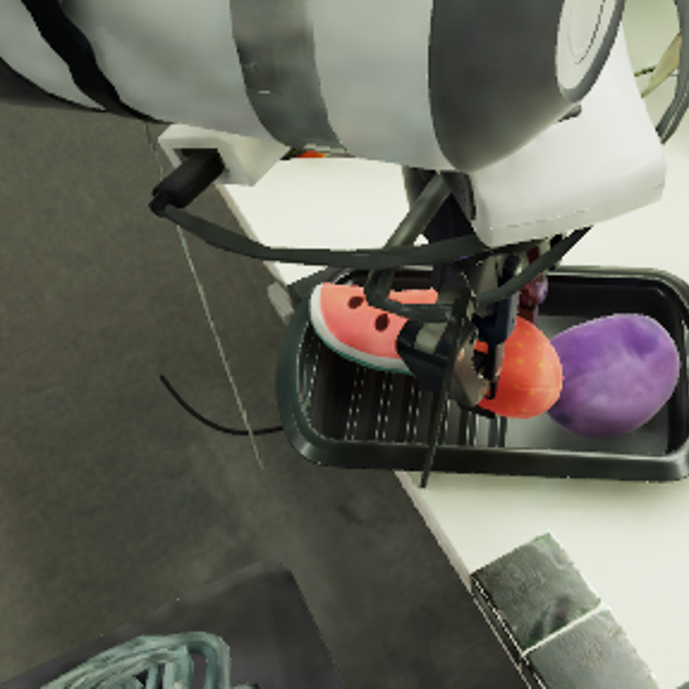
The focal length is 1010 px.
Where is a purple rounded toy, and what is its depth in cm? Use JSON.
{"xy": [623, 391], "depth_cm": 53.0}
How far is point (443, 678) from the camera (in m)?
1.275
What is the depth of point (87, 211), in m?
1.820
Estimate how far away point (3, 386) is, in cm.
157.4
